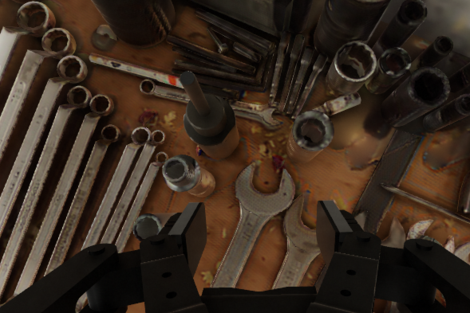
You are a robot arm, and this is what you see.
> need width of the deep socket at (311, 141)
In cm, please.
About 2.9 cm
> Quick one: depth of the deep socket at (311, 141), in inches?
About 10.8 in
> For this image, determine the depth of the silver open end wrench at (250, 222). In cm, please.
About 27.5 cm
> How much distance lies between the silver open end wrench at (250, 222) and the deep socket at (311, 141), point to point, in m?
About 0.090 m
